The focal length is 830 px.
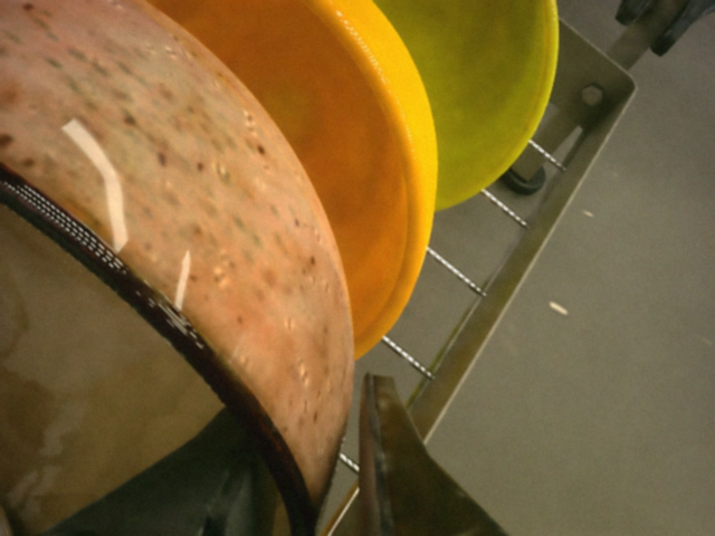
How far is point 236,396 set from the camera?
3.62 inches

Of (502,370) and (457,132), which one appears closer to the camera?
(457,132)

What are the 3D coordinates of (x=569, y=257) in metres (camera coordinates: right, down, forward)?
(0.092, -0.005, 0.361)

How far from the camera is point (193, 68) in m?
0.106

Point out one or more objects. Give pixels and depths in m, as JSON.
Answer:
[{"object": "silver dish rack", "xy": [585, 95], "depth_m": 0.314}]

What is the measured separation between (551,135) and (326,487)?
25.3cm

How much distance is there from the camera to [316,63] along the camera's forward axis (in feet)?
0.697

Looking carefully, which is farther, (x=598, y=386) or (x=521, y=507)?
(x=598, y=386)

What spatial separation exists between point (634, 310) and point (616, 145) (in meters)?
0.100

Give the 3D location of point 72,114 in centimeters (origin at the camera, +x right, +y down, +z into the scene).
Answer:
(-3.0, -1.6, 8.7)

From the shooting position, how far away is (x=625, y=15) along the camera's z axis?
0.292m

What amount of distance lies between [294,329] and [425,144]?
74mm

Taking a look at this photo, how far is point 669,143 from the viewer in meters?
0.440

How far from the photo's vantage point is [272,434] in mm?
97

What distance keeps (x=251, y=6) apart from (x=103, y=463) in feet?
0.380

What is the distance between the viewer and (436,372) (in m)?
0.235

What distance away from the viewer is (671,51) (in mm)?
492

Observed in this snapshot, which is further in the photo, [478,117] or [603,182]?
[603,182]
